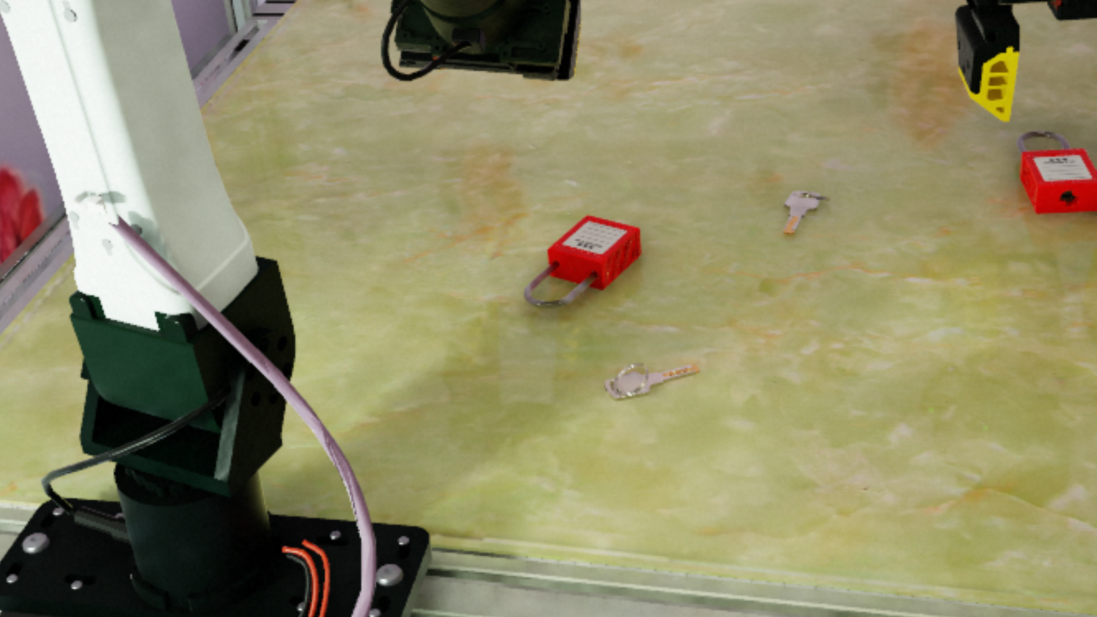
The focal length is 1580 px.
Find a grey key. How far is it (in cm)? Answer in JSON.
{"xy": [644, 385], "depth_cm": 82.8}
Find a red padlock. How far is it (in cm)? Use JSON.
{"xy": [1043, 170], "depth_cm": 95.6}
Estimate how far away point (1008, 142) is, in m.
1.03
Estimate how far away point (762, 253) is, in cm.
94.6
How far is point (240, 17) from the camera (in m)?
1.46
